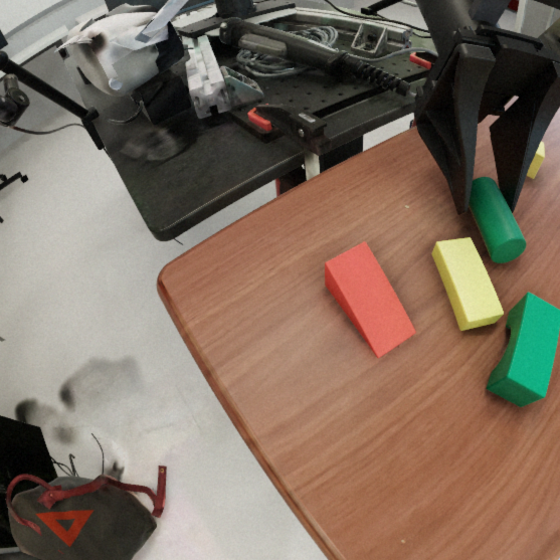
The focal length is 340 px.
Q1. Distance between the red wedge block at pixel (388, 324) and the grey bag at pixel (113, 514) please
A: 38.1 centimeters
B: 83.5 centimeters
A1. B

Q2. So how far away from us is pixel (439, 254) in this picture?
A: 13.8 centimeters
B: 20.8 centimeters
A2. B

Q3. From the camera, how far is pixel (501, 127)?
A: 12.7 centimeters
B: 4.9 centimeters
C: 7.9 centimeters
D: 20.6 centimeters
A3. D

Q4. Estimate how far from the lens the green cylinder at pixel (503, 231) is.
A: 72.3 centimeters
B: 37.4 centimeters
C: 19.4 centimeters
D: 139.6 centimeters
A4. C

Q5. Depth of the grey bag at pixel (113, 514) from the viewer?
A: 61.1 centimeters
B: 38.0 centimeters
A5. A

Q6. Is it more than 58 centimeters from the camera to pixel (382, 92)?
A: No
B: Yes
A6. A

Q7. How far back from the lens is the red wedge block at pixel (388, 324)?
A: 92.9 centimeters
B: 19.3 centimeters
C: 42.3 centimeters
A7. B

